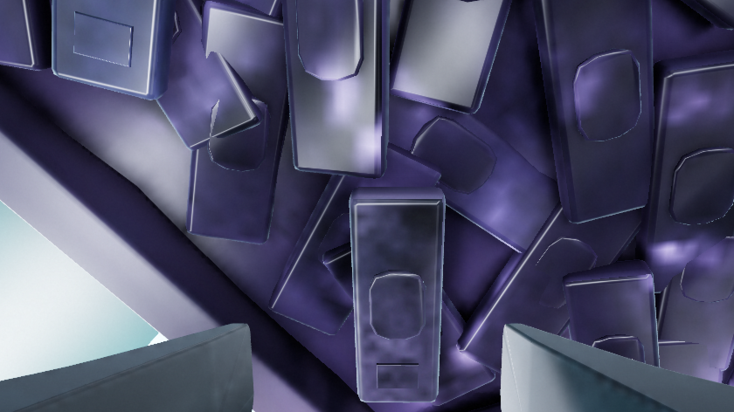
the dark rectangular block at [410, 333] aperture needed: 1.6 centimeters
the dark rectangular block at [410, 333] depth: 9.4 centimeters
